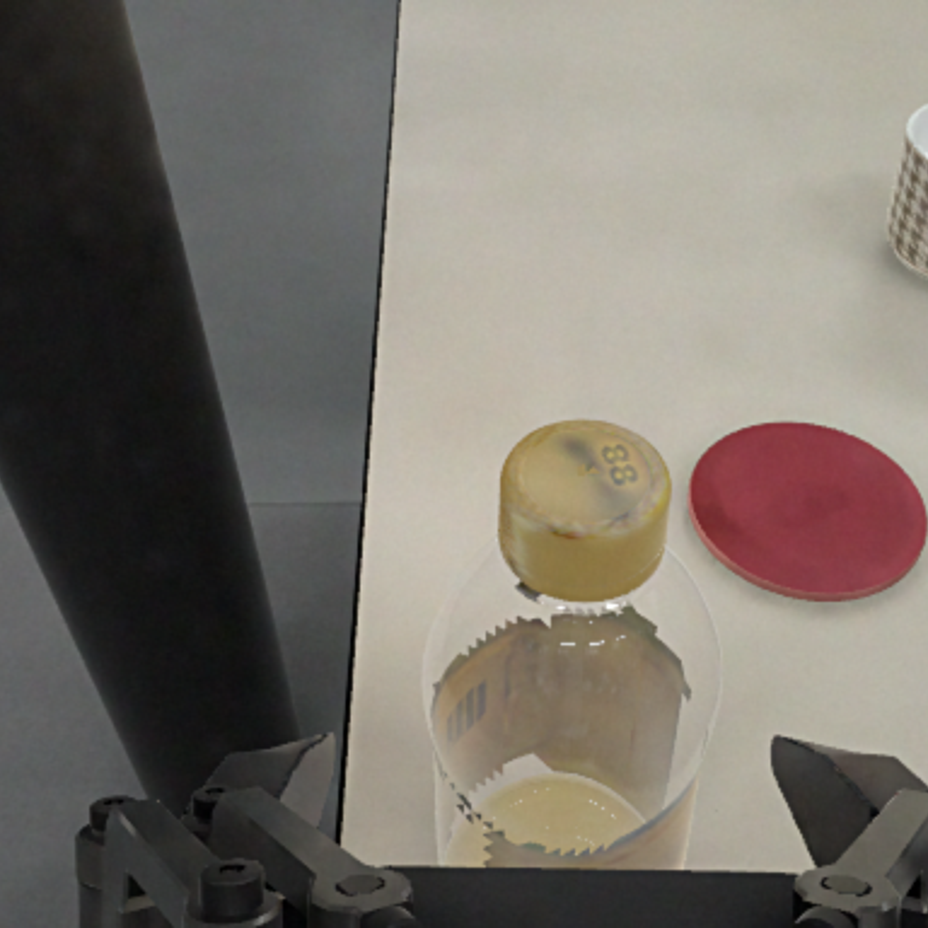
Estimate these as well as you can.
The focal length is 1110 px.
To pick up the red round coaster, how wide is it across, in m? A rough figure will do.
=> 0.09 m.
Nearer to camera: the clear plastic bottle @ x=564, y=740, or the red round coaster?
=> The clear plastic bottle.
